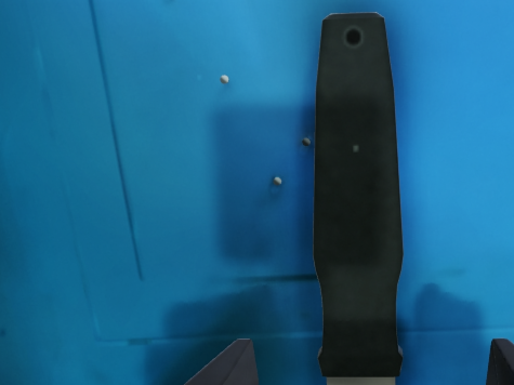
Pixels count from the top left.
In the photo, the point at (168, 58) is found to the left of the gripper.
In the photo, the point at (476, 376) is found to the right of the gripper.
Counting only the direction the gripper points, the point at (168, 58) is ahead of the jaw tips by 7.8 centimetres.
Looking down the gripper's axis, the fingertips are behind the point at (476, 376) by 5.3 centimetres.
